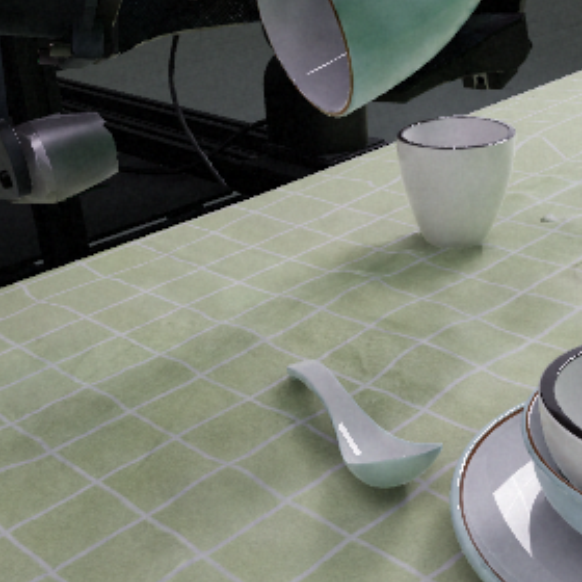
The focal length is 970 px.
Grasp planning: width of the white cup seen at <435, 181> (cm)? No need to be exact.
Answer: ~7cm
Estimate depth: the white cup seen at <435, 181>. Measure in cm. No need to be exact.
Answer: ~62cm
